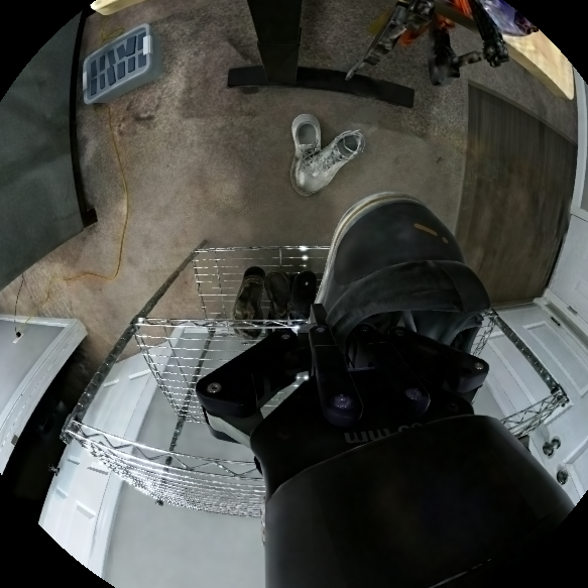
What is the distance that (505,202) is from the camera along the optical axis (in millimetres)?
842

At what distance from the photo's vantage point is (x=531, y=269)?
3.432 ft

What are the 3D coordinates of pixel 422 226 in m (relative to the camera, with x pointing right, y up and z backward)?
(0.062, 0.033, -0.104)

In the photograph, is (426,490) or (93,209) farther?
(93,209)

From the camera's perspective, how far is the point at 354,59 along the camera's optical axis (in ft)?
1.89

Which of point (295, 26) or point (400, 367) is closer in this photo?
point (400, 367)

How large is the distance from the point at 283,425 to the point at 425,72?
1.17 metres

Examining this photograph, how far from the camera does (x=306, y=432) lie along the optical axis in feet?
0.22

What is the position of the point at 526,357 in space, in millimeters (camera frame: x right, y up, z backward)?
(514, -147, -348)

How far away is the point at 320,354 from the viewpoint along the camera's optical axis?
0.10 m

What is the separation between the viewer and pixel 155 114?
0.66 metres

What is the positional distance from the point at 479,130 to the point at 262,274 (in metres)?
1.16

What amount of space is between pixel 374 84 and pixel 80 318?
2.02 meters

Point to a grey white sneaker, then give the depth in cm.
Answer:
(302, 131), 72.9 cm

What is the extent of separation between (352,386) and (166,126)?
105.7cm

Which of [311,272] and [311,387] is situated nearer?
[311,387]

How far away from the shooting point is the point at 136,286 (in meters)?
1.07

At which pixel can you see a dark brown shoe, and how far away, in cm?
(281, 294), 91.6 cm

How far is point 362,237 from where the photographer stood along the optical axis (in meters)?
0.12

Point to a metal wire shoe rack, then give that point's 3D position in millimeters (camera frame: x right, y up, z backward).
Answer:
[75,417], at (-348, -198, -238)
